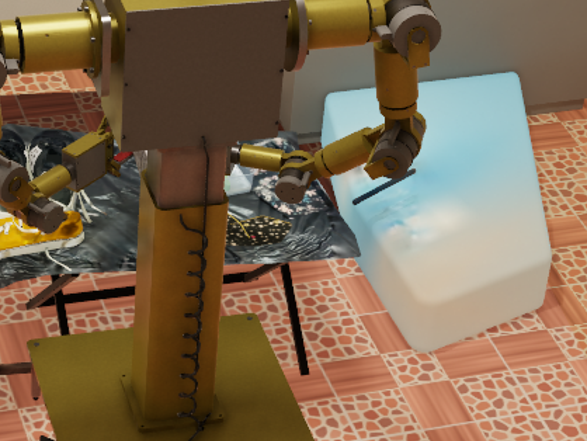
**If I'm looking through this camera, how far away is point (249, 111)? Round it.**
Somewhere near 385 cm.

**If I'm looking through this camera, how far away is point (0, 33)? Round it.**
Somewhere near 369 cm.

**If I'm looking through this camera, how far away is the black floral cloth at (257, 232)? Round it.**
Somewhere near 460 cm.

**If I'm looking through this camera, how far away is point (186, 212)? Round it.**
Somewhere near 396 cm.

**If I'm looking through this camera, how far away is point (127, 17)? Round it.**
Somewhere near 366 cm.

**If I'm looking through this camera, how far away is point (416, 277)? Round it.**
Somewhere near 492 cm.

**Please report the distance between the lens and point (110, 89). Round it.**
Roughly 385 cm.

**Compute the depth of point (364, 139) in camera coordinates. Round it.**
Around 425 cm.

